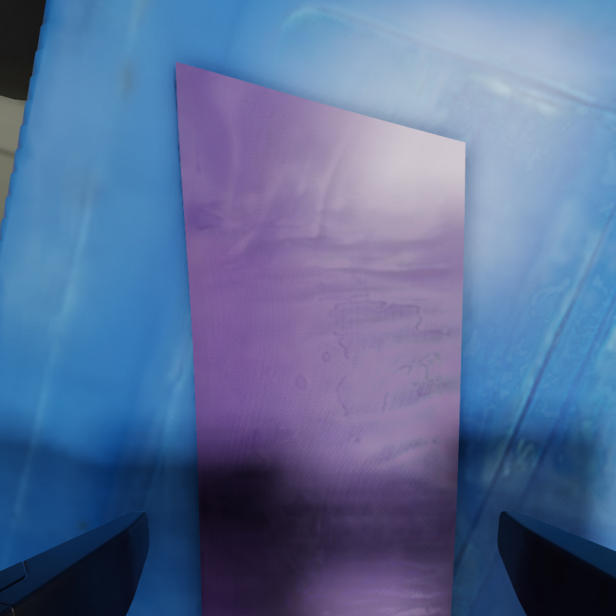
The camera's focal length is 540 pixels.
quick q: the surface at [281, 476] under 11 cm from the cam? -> No
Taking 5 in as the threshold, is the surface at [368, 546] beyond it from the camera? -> Yes
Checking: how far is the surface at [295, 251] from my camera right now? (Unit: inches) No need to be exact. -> I'd estimate 5 in.
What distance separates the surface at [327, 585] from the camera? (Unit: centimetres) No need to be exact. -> About 16 cm from the camera.
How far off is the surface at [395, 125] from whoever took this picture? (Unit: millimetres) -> It's roughly 125 mm from the lens.
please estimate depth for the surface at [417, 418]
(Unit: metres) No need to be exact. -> 0.15 m from the camera.
